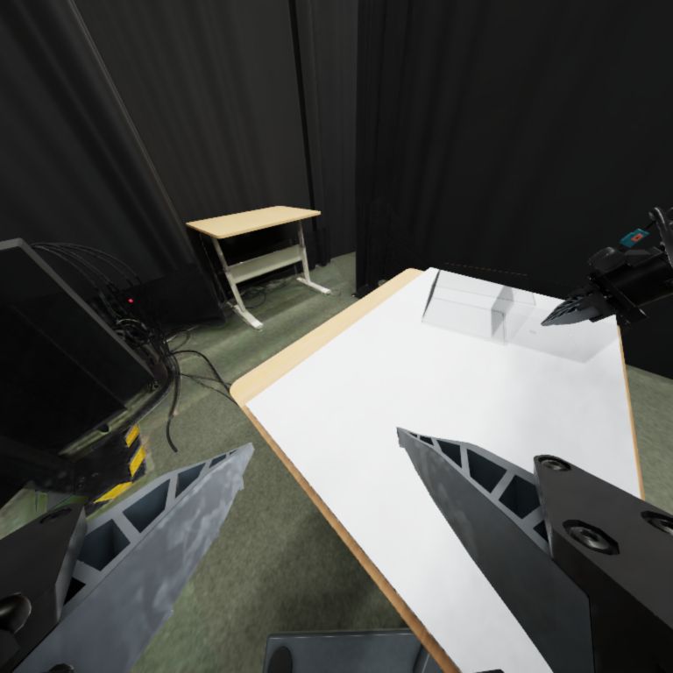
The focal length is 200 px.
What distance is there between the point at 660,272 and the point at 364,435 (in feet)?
1.558

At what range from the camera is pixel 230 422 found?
1.068m

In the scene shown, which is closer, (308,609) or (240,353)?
(308,609)

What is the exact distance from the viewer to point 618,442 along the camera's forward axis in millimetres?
301

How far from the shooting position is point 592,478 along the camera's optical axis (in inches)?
1.81

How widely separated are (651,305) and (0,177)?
10.378 ft

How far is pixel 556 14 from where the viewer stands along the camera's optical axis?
2.754ft

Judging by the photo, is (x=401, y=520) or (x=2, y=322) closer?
(x=401, y=520)

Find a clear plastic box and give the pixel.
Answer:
[474, 293]

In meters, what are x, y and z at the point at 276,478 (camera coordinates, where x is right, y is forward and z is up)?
(-0.260, 0.872, -0.614)

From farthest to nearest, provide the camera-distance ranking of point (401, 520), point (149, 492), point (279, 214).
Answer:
point (279, 214)
point (401, 520)
point (149, 492)

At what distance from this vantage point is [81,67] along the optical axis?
809 mm

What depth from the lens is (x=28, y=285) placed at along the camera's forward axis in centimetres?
75.5

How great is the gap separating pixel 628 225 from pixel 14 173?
2873mm

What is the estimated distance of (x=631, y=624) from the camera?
27 millimetres

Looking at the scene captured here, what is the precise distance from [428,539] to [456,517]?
0.255 meters

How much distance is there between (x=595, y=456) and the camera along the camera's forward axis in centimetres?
28.9

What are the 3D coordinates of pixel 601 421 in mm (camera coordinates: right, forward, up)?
(430, 326, -137)
